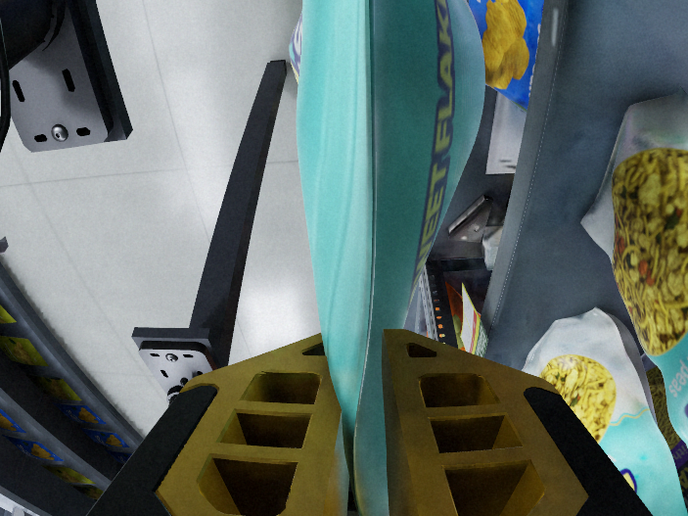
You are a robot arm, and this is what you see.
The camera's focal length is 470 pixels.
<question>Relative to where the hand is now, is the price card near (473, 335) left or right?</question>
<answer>The price card near (473, 335)? right.</answer>
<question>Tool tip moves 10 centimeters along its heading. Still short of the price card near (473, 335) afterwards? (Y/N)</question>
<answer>Y.</answer>
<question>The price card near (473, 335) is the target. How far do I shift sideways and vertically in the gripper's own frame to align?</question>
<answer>Move the gripper 12.1 centimeters right and 29.2 centimeters down.</answer>
